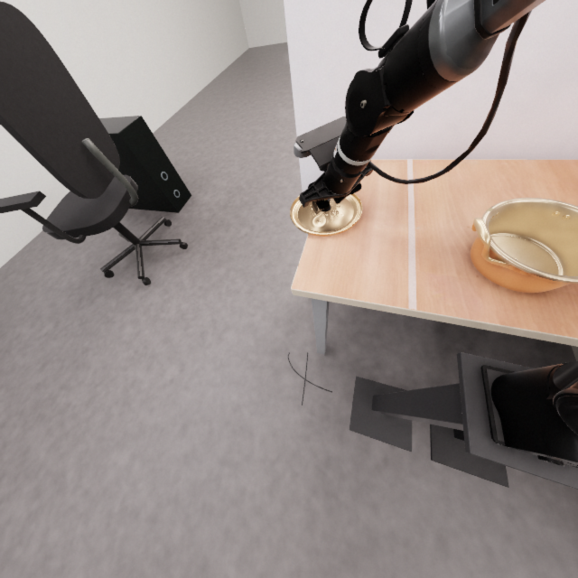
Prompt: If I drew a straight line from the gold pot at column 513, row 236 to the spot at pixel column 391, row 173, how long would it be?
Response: About 0.290 meters apart.

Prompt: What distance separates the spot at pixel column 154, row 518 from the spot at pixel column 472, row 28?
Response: 1.458 meters

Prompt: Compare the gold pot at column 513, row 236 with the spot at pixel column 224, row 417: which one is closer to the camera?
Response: Pretty sure it's the gold pot at column 513, row 236.

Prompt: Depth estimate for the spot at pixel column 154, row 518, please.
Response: Roughly 0.808 meters from the viewpoint.

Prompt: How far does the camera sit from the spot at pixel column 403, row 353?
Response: It's roughly 0.972 meters from the lens.

